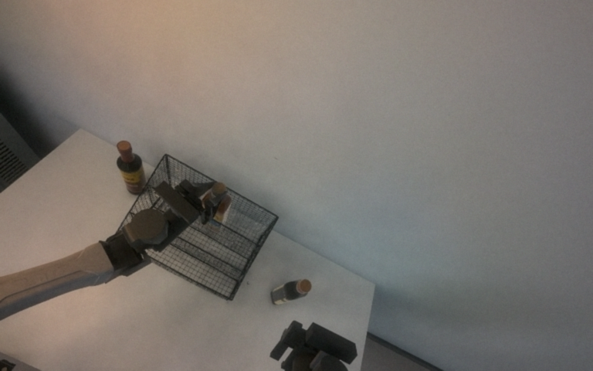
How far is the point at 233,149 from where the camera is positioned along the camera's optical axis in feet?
2.316

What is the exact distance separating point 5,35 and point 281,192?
0.803 meters

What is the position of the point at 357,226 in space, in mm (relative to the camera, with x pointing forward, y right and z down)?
(770, 171, 114)

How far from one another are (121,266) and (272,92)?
428 mm

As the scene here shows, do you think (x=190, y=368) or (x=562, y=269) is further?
(x=190, y=368)

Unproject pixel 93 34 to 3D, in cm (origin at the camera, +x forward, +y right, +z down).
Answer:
(57.3, -42.7, -31.7)

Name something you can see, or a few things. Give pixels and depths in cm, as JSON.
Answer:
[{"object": "black seasoning bottle", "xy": [286, 291], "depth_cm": 75.1}, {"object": "black wire rack", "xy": [254, 253], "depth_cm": 81.6}, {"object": "dark brown seasoning bottle", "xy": [129, 164], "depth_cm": 75.6}]

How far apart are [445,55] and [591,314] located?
0.800 m

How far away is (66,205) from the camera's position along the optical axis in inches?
32.30

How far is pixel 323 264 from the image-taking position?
1.007 metres

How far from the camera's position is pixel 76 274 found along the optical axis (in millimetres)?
453

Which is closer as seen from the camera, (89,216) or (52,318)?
(52,318)

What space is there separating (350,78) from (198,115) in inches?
15.10

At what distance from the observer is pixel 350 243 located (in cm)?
86.5

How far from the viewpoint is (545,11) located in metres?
0.296

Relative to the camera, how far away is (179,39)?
501 millimetres

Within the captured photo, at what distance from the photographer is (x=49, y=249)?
759 millimetres

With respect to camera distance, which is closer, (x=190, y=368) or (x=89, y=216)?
(x=190, y=368)
